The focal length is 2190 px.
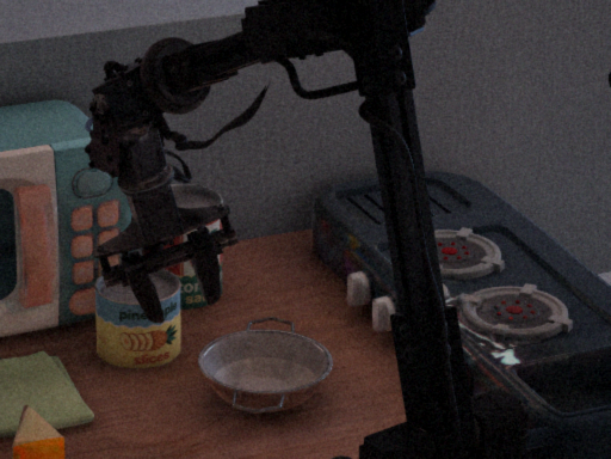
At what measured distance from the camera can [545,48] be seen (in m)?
1.93

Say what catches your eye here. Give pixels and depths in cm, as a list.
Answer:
- round metal container (242,378): 164.3 cm

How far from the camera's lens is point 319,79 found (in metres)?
1.85

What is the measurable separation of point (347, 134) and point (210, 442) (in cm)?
41.3

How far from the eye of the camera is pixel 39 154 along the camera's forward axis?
1.65 m

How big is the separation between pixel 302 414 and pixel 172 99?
0.30 meters

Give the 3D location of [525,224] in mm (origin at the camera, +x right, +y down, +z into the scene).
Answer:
(181, -4, 1804)

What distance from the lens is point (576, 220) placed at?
2.02 metres

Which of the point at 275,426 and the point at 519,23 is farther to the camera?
the point at 519,23

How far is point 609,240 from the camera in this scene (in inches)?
80.49

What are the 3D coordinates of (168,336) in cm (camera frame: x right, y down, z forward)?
(-10.3, 8.1, 166.0)

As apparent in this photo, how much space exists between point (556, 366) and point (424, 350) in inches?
14.01

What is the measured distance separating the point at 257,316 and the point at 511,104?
34.6cm

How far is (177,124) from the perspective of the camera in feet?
5.96

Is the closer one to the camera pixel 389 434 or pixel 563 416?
pixel 389 434

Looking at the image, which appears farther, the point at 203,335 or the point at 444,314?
the point at 203,335

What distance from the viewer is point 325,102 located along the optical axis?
6.114ft

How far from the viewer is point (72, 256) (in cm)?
169.6
